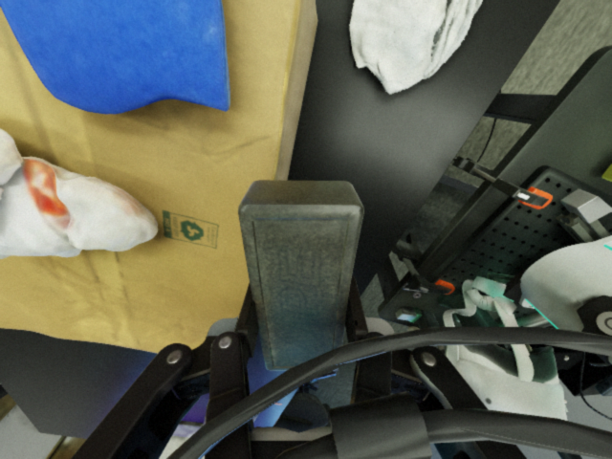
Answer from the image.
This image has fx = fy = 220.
(1) From the spot at pixel (359,327), how far is the spot at pixel (597,373)?
A: 90.6 cm B: 147.3 cm
Solution: A
(2) Which object has the greater depth, the dark grey whiteboard eraser at (287,224) or the spot at pixel (388,170)?
A: the spot at pixel (388,170) B: the dark grey whiteboard eraser at (287,224)
Solution: A
(3) For this image, determine the depth of the spot at pixel (225,206).
A: 19.1 cm B: 9.2 cm
Solution: A
(4) From the camera, how far is the spot at pixel (134,448)?
A: 12.1 cm B: 6.9 cm
Solution: B
(5) Which is nearer to the camera, would you say: the spot at pixel (597,373) or the spot at pixel (359,327)?
A: the spot at pixel (359,327) B: the spot at pixel (597,373)
Solution: A
(6) Checking: how far is the dark grey whiteboard eraser at (287,224) from the spot at pixel (134,448)?
A: 27.0 cm B: 18.5 cm C: 8.7 cm D: 12.7 cm
Solution: C
(7) The spot at pixel (448,172): more than 200 cm from the lens or not?
A: Yes B: No
Solution: B
(8) What distance is the spot at pixel (519,132) from the camera at?
A: 70.0 cm B: 46.4 cm C: 30.8 cm D: 105.5 cm
Solution: D
